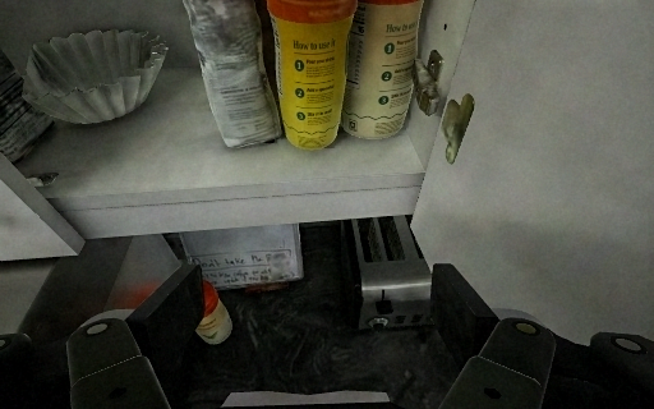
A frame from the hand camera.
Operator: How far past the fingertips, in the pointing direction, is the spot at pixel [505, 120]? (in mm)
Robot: Roughly 77 millimetres ahead of the tips.
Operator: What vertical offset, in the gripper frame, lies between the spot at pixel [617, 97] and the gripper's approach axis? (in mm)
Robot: Jog 71 millimetres up.
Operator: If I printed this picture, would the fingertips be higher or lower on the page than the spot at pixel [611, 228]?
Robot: The fingertips are lower in the picture.
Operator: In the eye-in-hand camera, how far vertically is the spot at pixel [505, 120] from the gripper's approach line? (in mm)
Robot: Estimate: 64 millimetres up.
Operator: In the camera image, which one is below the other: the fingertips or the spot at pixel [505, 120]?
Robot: The fingertips appear below the spot at pixel [505, 120] in the camera image.
